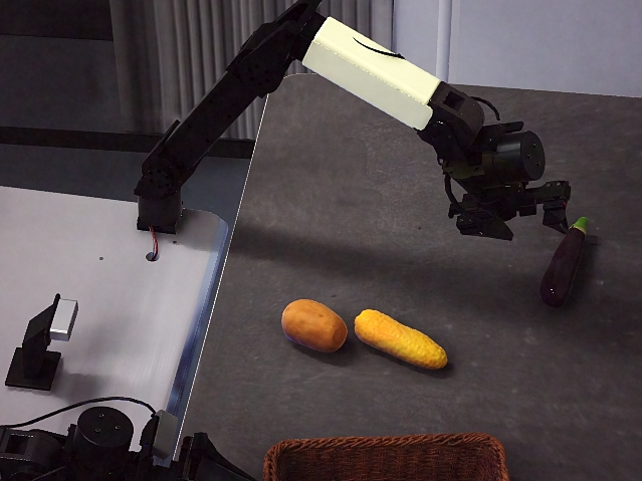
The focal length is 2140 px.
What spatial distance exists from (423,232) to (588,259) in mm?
230

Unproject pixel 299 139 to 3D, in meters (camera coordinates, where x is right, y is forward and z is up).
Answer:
(-0.031, 3.121, 0.148)

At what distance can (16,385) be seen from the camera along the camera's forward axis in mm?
2740

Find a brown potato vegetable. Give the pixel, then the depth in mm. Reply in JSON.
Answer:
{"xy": [298, 322], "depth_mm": 2767}

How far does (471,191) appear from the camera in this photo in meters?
2.699

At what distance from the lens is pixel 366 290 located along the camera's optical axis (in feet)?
9.444

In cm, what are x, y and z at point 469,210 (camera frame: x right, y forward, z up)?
(19.4, 279.6, 3.9)

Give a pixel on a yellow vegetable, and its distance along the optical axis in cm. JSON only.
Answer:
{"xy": [433, 357], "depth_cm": 274.2}

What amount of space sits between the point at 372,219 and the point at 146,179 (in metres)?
0.327

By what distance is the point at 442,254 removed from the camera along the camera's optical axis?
2929 millimetres

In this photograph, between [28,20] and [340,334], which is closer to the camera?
[340,334]

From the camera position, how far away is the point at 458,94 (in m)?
2.655

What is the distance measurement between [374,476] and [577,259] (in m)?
0.469

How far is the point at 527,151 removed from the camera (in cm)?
264.2

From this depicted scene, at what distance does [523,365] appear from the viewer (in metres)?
2.769

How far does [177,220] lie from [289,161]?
0.216 m

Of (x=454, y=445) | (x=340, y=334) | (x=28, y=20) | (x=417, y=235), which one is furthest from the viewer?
(x=28, y=20)

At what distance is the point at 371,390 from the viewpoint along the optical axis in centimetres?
274.0

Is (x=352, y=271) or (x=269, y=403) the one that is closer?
(x=269, y=403)

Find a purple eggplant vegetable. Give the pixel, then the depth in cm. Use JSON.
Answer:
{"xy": [558, 282], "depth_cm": 282.3}
